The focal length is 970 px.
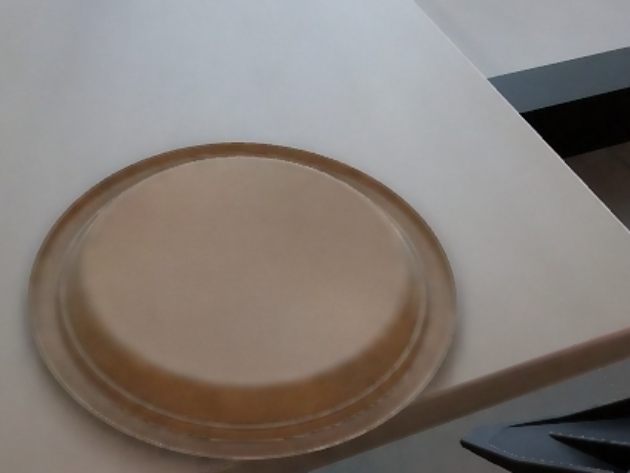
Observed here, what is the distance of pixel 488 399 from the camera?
51.0 centimetres

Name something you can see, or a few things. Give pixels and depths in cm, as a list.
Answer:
- light brown plate (129,313): 48.0 cm

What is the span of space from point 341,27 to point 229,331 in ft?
1.05

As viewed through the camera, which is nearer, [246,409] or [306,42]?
[246,409]

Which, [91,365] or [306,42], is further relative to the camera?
[306,42]

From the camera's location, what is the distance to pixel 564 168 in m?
0.62

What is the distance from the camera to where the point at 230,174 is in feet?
1.84

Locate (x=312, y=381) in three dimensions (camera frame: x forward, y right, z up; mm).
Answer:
(460, -1, -69)

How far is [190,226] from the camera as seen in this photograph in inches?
20.76

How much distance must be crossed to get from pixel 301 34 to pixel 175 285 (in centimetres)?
28.1

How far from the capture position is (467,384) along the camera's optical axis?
491 mm

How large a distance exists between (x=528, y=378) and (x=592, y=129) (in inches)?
54.40

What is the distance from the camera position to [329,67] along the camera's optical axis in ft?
2.23

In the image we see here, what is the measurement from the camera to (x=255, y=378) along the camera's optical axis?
1.498ft

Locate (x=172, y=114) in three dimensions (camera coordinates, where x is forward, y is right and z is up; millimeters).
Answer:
(631, -93, 79)

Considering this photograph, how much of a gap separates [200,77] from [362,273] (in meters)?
0.22

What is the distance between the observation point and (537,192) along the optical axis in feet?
1.97

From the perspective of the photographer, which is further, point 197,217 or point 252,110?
point 252,110
